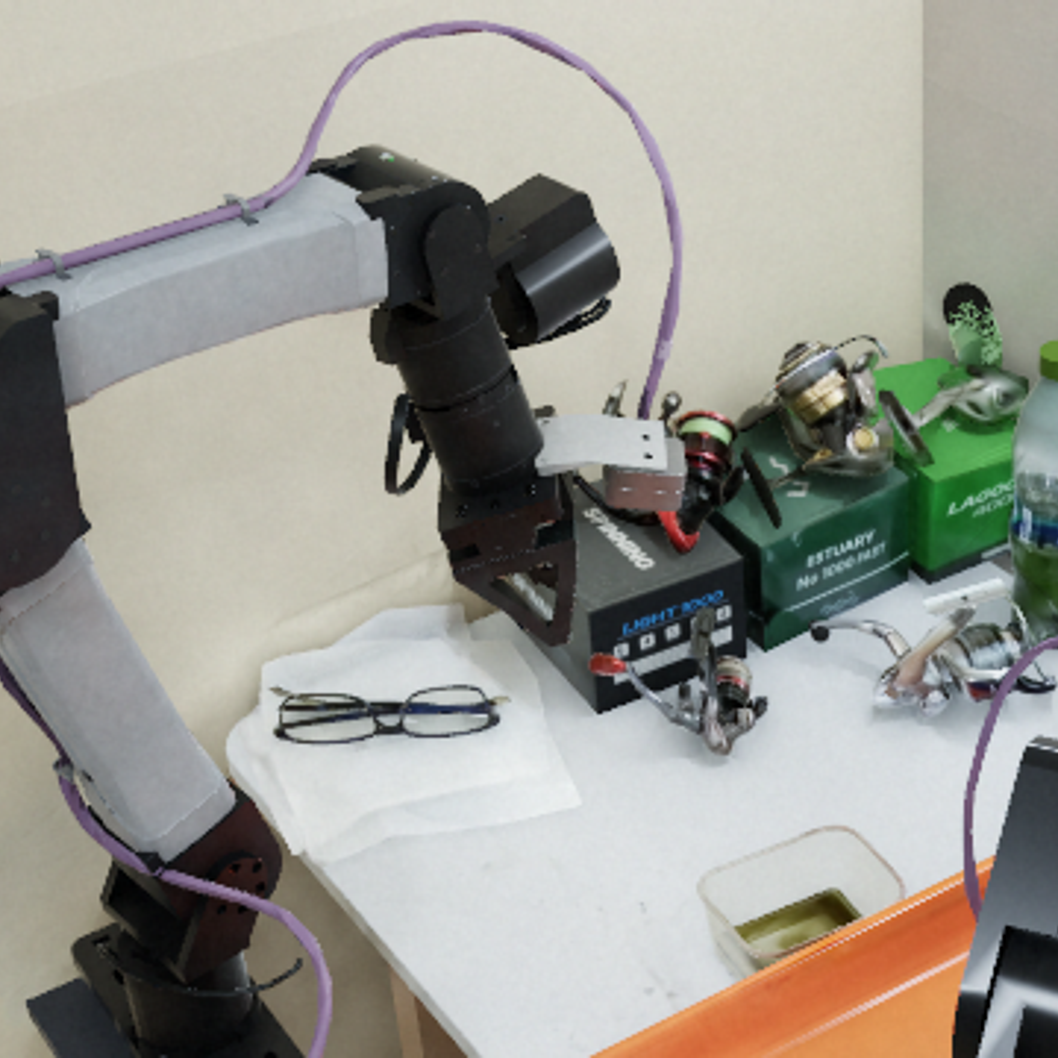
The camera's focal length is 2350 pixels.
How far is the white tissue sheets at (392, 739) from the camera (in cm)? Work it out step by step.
True size ≈ 19.5 cm
Edge pixels: (261, 788), (537, 687)
Apparent size = √((537 − 261)² + (788 − 687)²) = 294 px
Depth = focal length × true size / apparent size = 2350 × 19.5 / 294 = 155.9 cm
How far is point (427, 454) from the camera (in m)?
1.26
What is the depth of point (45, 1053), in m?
1.62
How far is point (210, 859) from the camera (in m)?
1.19
